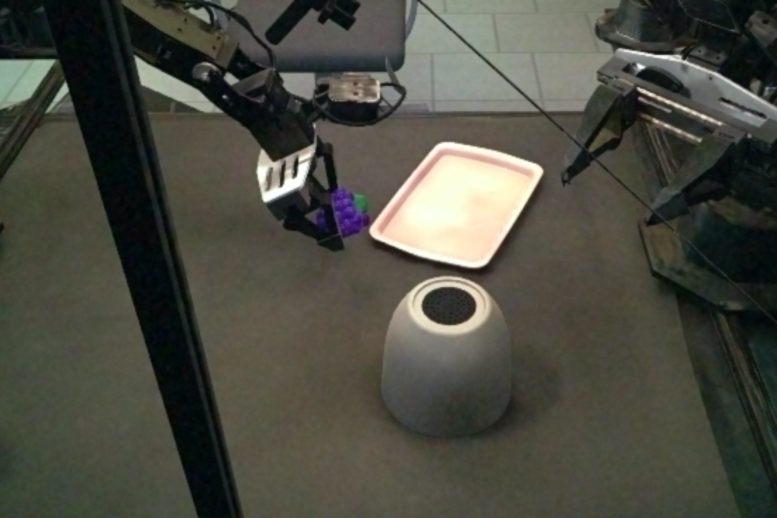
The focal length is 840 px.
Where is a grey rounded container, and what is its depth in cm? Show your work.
Pixel: (470, 339)
Endpoints: (446, 275), (446, 437)
Apparent size = 437 - 275 = 162 px
Physical size: about 14.6 cm
Distance = focal length * physical size / apparent size = 840 * 14.6 / 162 = 75.7 cm
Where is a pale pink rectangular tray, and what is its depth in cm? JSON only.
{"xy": [456, 218], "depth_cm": 99.7}
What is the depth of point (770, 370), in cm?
81.8
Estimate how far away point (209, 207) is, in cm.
102.4
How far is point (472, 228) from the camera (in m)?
0.98
